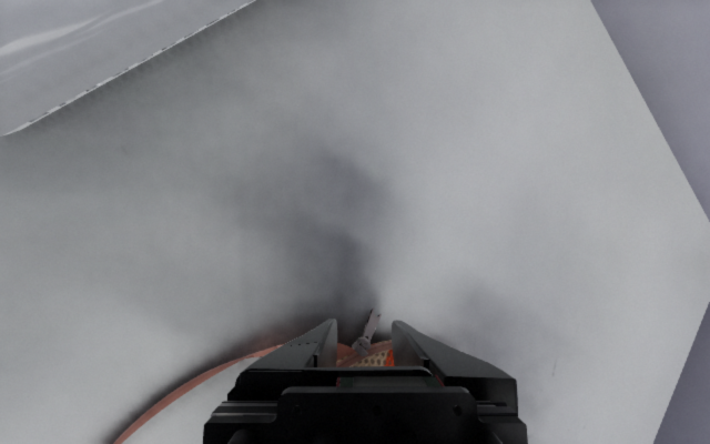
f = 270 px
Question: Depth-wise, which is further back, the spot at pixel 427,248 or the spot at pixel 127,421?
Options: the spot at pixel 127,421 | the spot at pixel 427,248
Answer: the spot at pixel 427,248

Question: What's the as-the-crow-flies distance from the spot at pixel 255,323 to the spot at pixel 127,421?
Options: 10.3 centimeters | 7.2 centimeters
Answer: 7.2 centimeters

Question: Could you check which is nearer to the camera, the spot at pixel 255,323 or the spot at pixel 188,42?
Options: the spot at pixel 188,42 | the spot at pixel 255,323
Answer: the spot at pixel 188,42

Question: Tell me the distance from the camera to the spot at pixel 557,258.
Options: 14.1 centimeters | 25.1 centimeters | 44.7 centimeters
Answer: 25.1 centimeters

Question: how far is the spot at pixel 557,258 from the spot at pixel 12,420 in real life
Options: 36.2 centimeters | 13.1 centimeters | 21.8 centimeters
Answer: 36.2 centimeters

